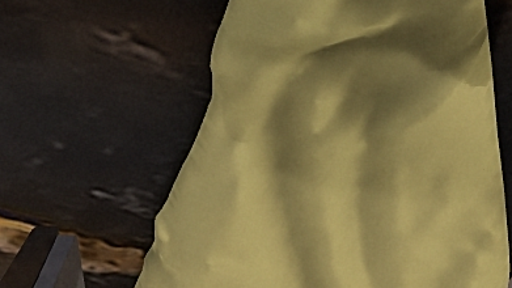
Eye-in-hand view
Distance from the jaw tips to the yellow-green cloth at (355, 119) along the approach axis? around 6 cm
my fingertips and the spot at (218, 166): how far apart? around 8 cm
left or right for the spot at (396, 122) right
